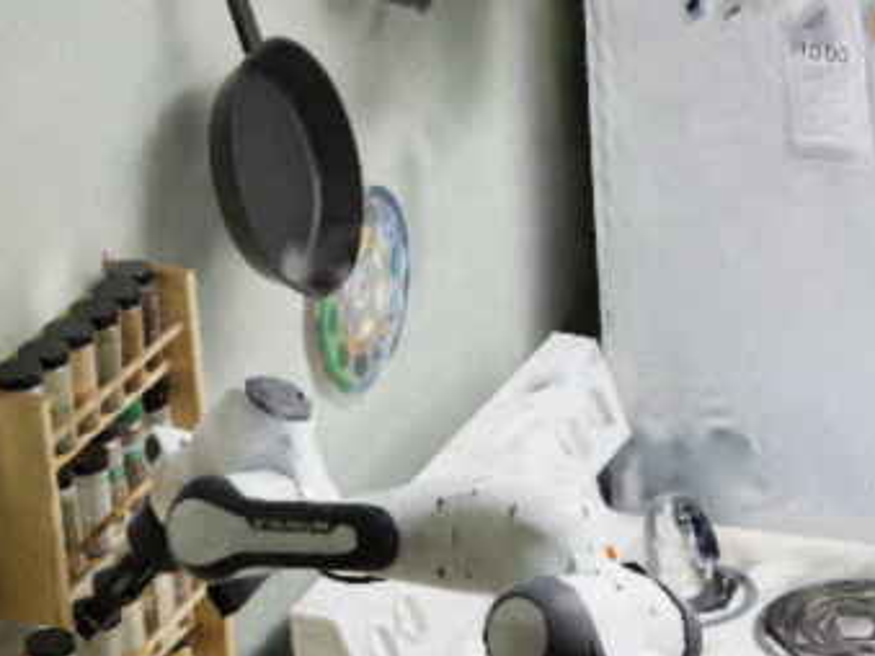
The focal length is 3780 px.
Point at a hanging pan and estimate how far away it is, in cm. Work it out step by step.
Position in the image: (272, 99)
Opposite edges: (285, 36), (285, 286)
Apparent size = 286 - 36 = 250 px
Real size: about 26.9 cm
Distance from the camera = focal length * real size / apparent size = 3780 * 26.9 / 250 = 406.7 cm
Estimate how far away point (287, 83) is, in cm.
394.2
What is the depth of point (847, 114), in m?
4.468
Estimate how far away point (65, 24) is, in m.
3.644
